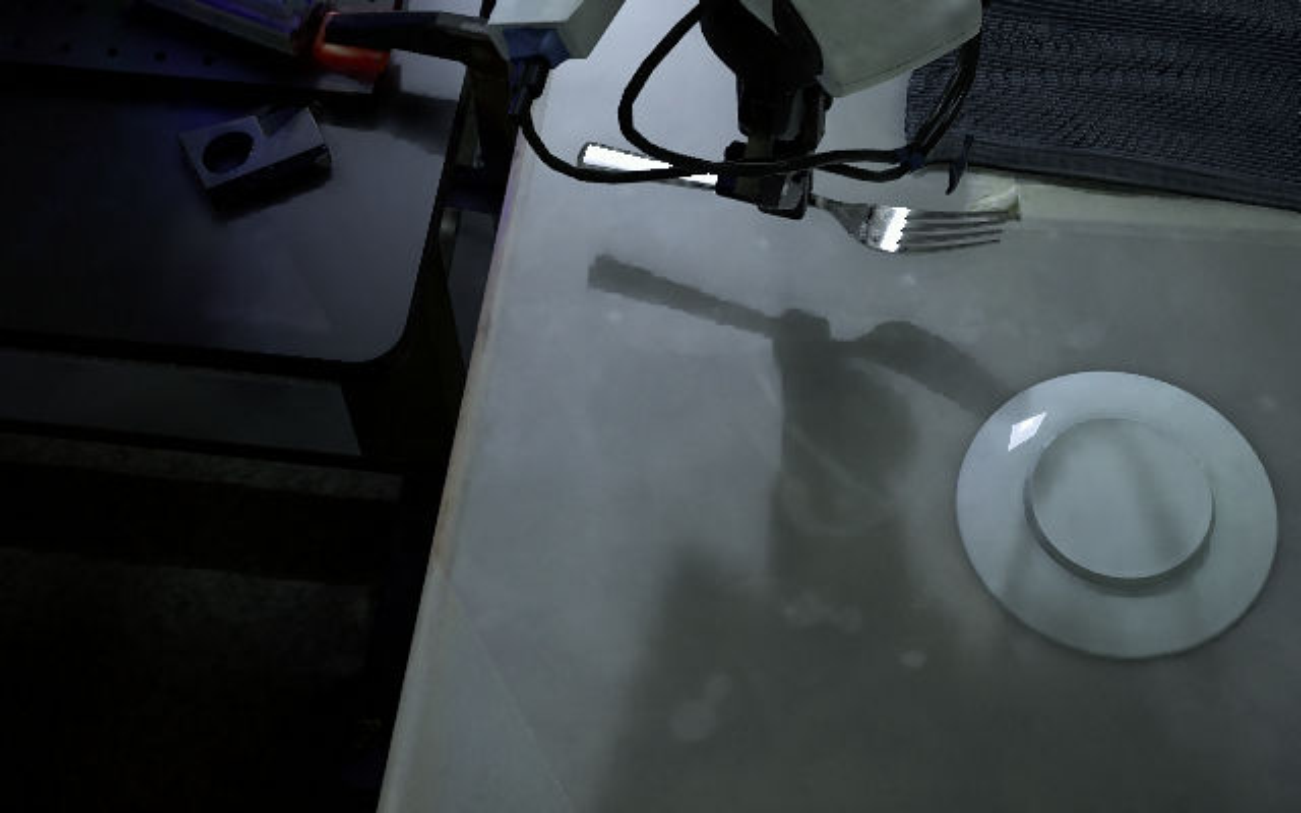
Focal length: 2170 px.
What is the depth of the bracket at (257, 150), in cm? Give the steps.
True size ≈ 6.4 cm
Edge pixels: (195, 173), (318, 128)
Apparent size = √((318 - 195)² + (173 - 128)²) = 131 px
Distance from the camera = focal length × true size / apparent size = 2170 × 6.4 / 131 = 106.0 cm
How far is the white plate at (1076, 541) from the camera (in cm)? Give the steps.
True size ≈ 13.8 cm
Edge pixels: (957, 515), (1276, 515)
Apparent size = 1276 - 957 = 319 px
Distance from the camera = focal length × true size / apparent size = 2170 × 13.8 / 319 = 93.9 cm
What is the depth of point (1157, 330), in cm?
99.5
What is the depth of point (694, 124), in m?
1.060
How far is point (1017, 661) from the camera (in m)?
0.918
